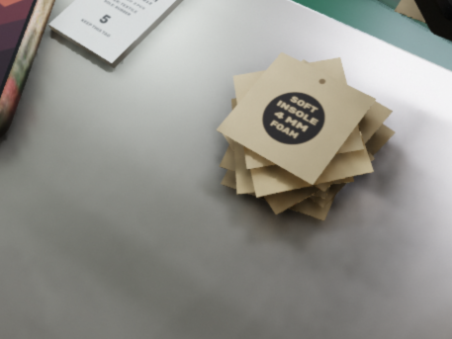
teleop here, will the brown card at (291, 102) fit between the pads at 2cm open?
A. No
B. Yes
A. No
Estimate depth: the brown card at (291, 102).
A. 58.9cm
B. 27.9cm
B. 27.9cm
